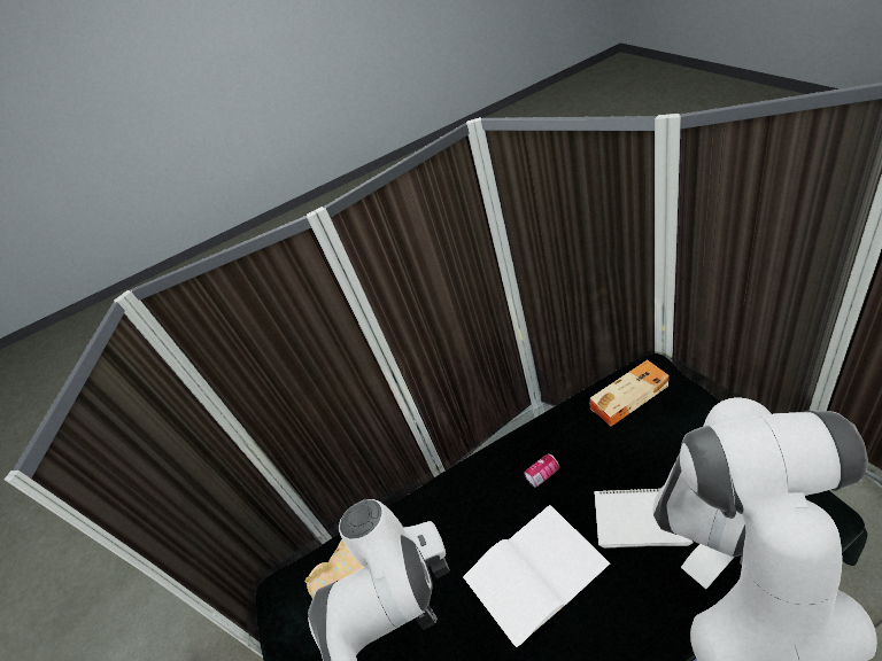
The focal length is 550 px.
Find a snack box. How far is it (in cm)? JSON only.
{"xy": [609, 409], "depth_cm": 156.9}
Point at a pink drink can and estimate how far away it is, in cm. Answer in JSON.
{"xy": [550, 467], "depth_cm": 149.4}
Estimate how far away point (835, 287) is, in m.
1.469
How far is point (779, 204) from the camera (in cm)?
133.7
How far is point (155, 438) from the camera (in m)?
1.328
